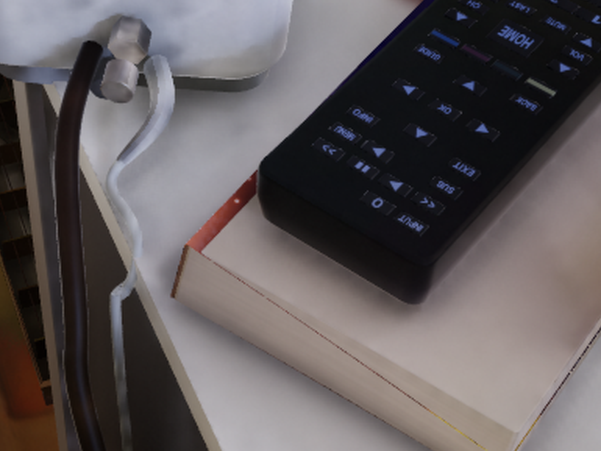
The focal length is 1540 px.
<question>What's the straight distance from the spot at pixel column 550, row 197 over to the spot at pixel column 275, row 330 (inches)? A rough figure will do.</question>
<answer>3 in</answer>
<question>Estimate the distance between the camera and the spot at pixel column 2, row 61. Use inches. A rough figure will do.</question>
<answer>19 in</answer>
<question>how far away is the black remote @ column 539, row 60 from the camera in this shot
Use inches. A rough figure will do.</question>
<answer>17 in</answer>
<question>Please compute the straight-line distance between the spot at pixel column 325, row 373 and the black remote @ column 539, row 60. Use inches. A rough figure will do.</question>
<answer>4 in</answer>
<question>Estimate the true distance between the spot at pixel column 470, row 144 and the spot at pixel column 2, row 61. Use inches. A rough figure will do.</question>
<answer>6 in</answer>
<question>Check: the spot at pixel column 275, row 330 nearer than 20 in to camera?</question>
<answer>yes</answer>
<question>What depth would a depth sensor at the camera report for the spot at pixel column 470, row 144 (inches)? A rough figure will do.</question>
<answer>16 in</answer>
